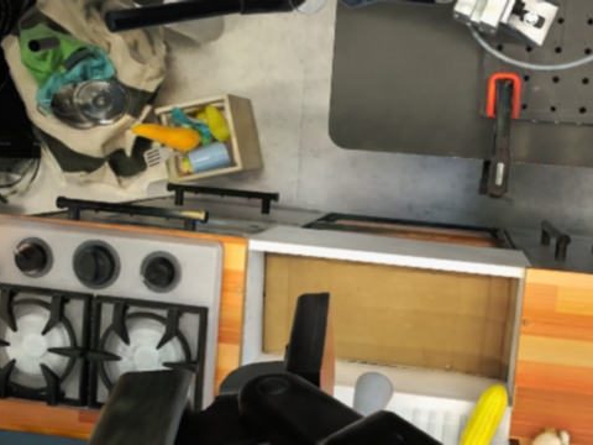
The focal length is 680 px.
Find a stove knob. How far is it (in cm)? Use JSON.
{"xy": [103, 261], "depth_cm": 79.2}
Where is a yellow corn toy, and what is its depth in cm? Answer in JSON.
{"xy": [493, 414], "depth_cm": 75.3}
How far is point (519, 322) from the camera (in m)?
0.80
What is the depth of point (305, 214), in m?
1.28
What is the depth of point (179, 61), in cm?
135.5
